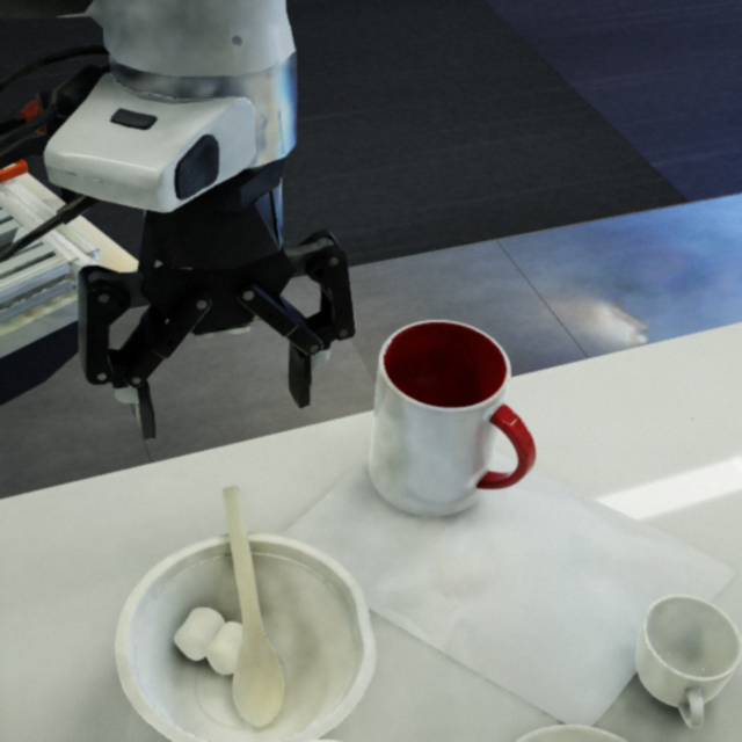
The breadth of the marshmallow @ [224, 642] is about 1.9cm.
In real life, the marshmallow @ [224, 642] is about 3.2cm long.
